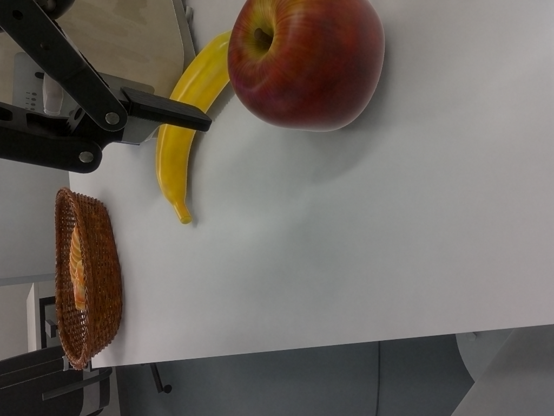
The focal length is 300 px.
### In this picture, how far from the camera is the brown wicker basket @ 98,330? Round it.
0.49 metres

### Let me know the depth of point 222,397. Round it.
1.69 metres

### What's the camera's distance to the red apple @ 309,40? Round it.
0.13 metres

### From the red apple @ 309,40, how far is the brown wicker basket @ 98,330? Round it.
0.54 metres

